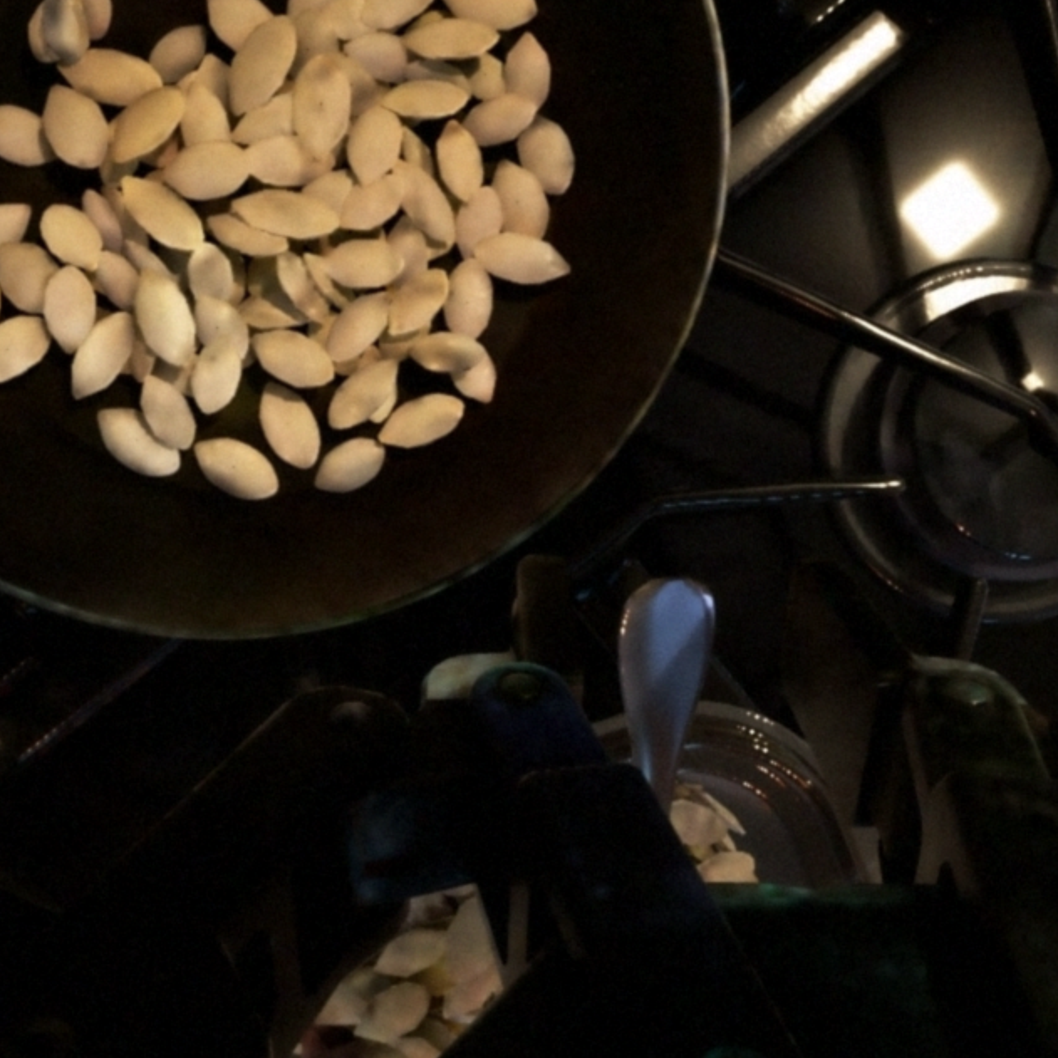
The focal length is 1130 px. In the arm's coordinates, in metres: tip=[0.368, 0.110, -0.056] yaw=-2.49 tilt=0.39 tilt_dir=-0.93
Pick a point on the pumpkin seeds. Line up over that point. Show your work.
Pumpkin seeds: at (356, 49)
Going straight down, the gripper lands at: (663, 616)
Error right in the picture ≈ -0.057 m
Error up in the picture ≈ 0.119 m
Picture right, in the arm's axes = (cos(yaw), sin(yaw)) = (cos(-2.49), sin(-2.49)) = (-0.795, -0.606)
Picture up, in the arm's axes = (-sin(yaw), cos(yaw)) = (0.606, -0.795)
Move = error right × picture right + error up × picture up = -0.057 × (-0.795, -0.606) + 0.119 × (0.606, -0.795) = (0.117, -0.060) m
Target = tip + move = (0.368, 0.110) + (0.117, -0.060) = (0.485, 0.050) m
Distance to move = √(0.117² + (-0.060)²) = 0.131 m
Lined up to begin with (within 0.02 m)? 0.131 ≥ 0.02, so no
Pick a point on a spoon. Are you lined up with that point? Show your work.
Spoon: at (661, 629)
Going straight down, the gripper lands at: (663, 616)
Error right in the picture ≈ 0.000 m
Error up in the picture ≈ -0.002 m
Picture right, in the arm's axes = (cos(yaw), sin(yaw)) = (cos(-2.49), sin(-2.49)) = (-0.795, -0.606)
Picture up, in the arm's axes = (-sin(yaw), cos(yaw)) = (0.606, -0.795)
Move = error right × picture right + error up × picture up = 0.000 × (-0.795, -0.606) + (-0.002) × (0.606, -0.795) = (-0.001, 0.002) m
Target = tip + move = (0.368, 0.110) + (-0.001, 0.002) = (0.367, 0.112) m
Distance to move = √((-0.001)² + 0.002²) = 0.002 m
Lined up (within 0.02 m)? 0.002 < 0.02, so yes
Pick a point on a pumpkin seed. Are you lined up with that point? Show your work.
Pumpkin seed: at (129, 441)
Going straight down, the gripper lands at: (663, 616)
Error right in the picture ≈ -0.108 m
Error up in the picture ≈ 0.033 m
Picture right, in the arm's axes = (cos(yaw), sin(yaw)) = (cos(-2.49), sin(-2.49)) = (-0.795, -0.606)
Picture up, in the arm's axes = (-sin(yaw), cos(yaw)) = (0.606, -0.795)
Move = error right × picture right + error up × picture up = -0.108 × (-0.795, -0.606) + 0.033 × (0.606, -0.795) = (0.106, 0.039) m
Target = tip + move = (0.368, 0.110) + (0.106, 0.039) = (0.474, 0.149) m
Distance to move = √(0.106² + 0.039²) = 0.113 m
Lined up (within 0.02 m)? 0.113 ≥ 0.02, so no
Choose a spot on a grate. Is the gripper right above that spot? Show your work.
Grate: at (757, 143)
Going straight down, the gripper lands at: (663, 616)
Error right in the picture ≈ 0.044 m
Error up in the picture ≈ 0.116 m
Picture right, in the arm's axes = (cos(yaw), sin(yaw)) = (cos(-2.49), sin(-2.49)) = (-0.795, -0.606)
Picture up, in the arm's axes = (-sin(yaw), cos(yaw)) = (0.606, -0.795)
Move = error right × picture right + error up × picture up = 0.044 × (-0.795, -0.606) + 0.116 × (0.606, -0.795) = (0.035, -0.119) m
Target = tip + move = (0.368, 0.110) + (0.035, -0.119) = (0.403, -0.009) m
Distance to move = √(0.035² + (-0.119)²) = 0.124 m
Lined up (within 0.02 m)? 0.124 ≥ 0.02, so no
